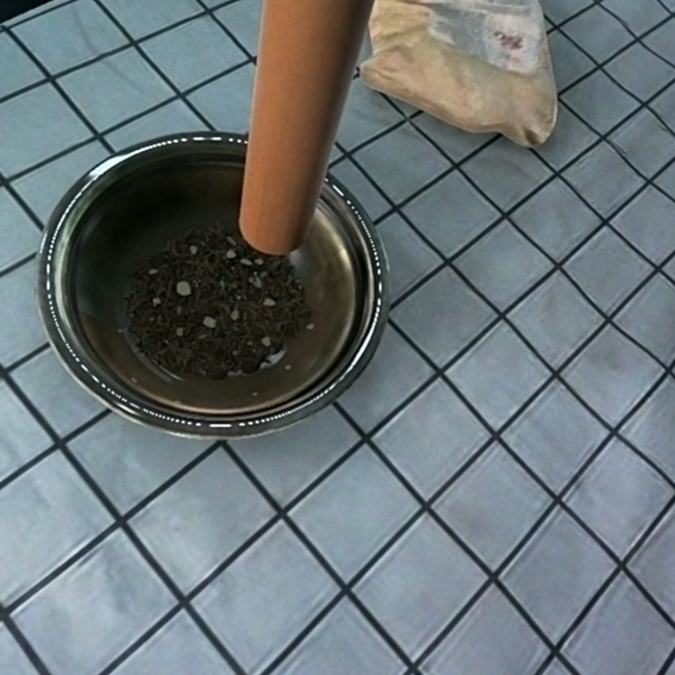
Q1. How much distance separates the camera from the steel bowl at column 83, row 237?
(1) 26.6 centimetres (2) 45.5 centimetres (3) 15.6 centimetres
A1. (1)

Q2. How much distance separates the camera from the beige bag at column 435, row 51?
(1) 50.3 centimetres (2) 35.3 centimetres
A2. (2)

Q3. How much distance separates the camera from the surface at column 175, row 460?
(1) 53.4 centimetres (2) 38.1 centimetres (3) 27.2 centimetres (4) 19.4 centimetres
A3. (3)

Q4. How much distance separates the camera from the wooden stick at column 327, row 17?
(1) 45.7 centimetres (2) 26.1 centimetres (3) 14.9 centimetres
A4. (3)

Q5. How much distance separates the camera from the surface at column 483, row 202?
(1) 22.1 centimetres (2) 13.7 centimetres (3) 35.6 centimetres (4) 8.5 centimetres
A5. (3)

